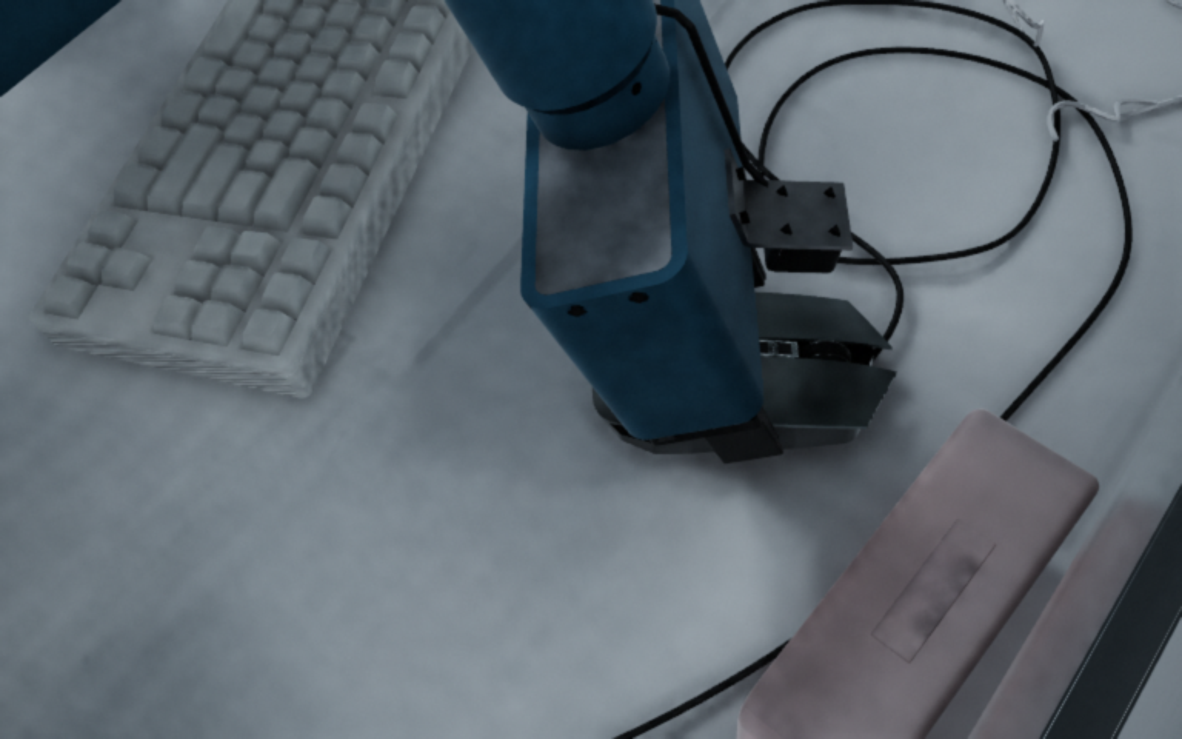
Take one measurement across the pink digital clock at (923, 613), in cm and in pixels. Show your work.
Actual size ≈ 4.6 cm
Edges: (854, 559), (981, 658)
Size in the image = √((981 - 854)² + (658 - 559)²) = 161 px
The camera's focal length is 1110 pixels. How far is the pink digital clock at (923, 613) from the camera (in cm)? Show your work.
Distance from the camera = focal length × actual size / size in the image = 1110 × 4.6 / 161 = 31.7 cm
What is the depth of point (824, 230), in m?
0.368
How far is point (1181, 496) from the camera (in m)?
0.160
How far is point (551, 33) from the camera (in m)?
0.273
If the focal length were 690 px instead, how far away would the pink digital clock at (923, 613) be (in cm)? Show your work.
Distance from the camera = focal length × actual size / size in the image = 690 × 4.6 / 161 = 19.7 cm
